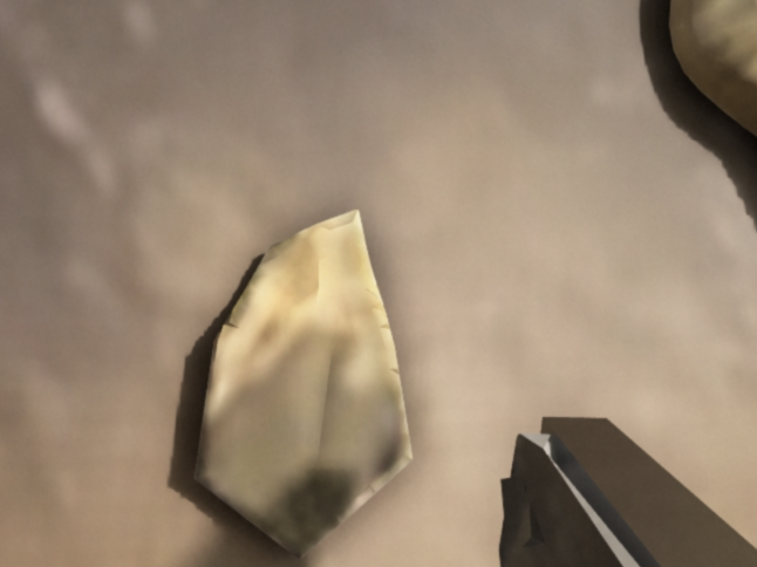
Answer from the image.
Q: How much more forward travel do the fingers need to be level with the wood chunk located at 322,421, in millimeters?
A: 33 mm
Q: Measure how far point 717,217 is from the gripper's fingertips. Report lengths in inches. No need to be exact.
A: 3 in
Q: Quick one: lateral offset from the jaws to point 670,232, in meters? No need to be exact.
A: 0.05 m right
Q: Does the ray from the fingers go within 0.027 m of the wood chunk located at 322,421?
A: yep
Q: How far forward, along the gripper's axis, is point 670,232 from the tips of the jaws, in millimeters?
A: 51 mm
